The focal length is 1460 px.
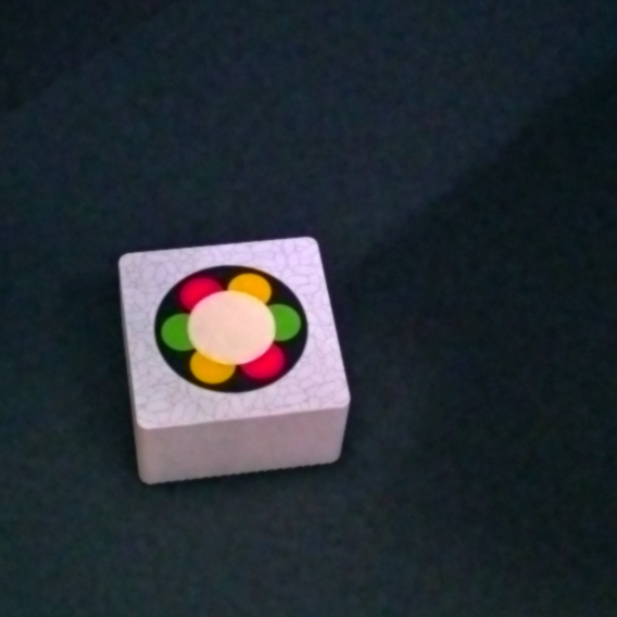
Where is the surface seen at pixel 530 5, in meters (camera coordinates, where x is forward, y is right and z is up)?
(0.346, 0.053, 0.072)

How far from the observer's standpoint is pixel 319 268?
0.271 m

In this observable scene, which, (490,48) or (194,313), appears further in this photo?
(490,48)

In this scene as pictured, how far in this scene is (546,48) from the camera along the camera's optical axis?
338mm

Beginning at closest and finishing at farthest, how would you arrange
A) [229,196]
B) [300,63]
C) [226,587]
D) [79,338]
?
[226,587], [79,338], [229,196], [300,63]

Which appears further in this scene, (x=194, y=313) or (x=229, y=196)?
(x=229, y=196)

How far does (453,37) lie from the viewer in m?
0.338

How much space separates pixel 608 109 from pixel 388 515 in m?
0.116

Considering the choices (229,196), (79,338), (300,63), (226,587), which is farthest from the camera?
(300,63)

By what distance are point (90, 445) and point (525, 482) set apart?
81mm

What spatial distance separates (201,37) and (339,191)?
2.08 inches

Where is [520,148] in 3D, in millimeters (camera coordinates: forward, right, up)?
(320, 47, 35)

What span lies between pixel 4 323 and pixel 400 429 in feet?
0.262

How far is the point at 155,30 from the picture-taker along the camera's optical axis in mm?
331

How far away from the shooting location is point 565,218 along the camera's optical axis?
1.016ft

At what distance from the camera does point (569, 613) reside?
0.852 feet

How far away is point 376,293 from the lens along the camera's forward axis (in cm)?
29.5

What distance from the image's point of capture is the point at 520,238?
0.306 meters

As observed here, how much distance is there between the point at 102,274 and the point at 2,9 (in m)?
0.080

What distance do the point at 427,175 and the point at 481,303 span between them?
0.034 m

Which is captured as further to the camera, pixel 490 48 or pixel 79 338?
pixel 490 48

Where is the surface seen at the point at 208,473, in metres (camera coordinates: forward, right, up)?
(0.267, -0.018, -0.030)

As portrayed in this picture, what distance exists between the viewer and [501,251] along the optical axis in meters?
0.304
